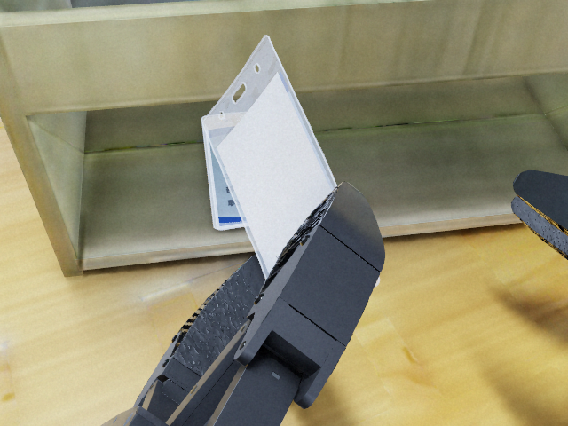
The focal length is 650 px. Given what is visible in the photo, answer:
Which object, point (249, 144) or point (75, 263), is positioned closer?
point (249, 144)

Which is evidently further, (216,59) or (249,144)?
(216,59)

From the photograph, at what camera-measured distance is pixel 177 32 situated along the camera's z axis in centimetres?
31.3

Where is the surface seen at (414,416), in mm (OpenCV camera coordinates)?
(78, 122, 387)

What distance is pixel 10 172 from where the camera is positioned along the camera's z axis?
50.7cm

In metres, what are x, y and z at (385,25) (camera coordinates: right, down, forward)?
(0.052, -0.096, 0.330)

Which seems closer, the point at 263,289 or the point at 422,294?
the point at 263,289

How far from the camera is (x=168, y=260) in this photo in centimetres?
44.6

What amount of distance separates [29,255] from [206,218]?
12.7cm

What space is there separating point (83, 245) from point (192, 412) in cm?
26.1

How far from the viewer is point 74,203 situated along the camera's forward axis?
0.441 metres

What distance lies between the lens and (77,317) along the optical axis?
1.390 ft

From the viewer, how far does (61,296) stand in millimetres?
433

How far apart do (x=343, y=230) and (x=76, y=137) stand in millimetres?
314

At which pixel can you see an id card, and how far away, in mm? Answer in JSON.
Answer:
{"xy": [289, 153], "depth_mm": 282}

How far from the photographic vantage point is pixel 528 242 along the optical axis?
1.565 feet

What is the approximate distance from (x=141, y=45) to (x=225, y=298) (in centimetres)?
12.9

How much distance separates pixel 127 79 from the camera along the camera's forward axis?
1.080 ft
